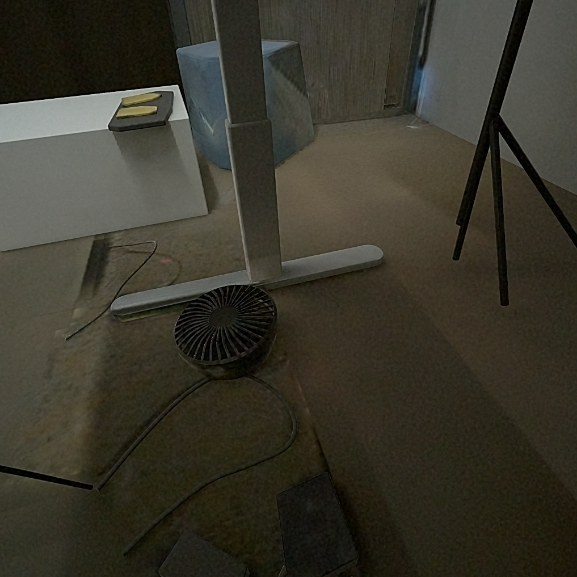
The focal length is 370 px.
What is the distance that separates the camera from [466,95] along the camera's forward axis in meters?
1.58

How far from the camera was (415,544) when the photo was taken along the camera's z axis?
1.615ft

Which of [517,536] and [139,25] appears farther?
[139,25]

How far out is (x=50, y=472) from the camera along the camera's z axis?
0.59 m

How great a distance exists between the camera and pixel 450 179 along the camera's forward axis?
1.33m

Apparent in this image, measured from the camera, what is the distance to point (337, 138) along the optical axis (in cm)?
172.9

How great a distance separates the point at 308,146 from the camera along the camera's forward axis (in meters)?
1.67

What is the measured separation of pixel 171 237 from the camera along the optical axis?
1.12 metres

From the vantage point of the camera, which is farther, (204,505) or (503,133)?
(503,133)

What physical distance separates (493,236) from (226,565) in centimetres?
99.8

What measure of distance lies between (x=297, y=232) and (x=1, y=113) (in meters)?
1.00

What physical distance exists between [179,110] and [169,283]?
0.52 meters

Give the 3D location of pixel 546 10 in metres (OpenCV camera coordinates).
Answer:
(0.822, -0.885, 1.190)

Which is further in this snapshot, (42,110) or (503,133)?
(42,110)

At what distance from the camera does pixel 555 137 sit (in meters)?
1.24

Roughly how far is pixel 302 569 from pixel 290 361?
347 millimetres

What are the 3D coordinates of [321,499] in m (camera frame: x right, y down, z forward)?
(0.046, 0.290, 0.513)

